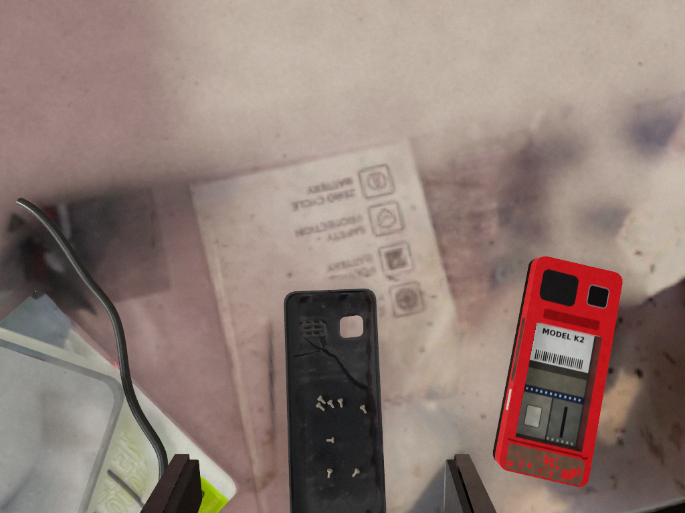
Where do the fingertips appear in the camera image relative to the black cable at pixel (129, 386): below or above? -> Below.
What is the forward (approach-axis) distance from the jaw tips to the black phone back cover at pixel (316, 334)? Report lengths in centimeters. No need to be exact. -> 13cm.
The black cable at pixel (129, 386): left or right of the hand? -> Left.
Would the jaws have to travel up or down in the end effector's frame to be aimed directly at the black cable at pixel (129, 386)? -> Down.
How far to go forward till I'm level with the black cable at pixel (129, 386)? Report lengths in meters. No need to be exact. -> 0.11m.
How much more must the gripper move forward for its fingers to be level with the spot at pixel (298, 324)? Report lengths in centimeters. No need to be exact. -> 13cm.
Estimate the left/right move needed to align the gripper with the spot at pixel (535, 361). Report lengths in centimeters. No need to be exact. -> 11cm to the right.
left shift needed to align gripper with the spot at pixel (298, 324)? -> Yes.
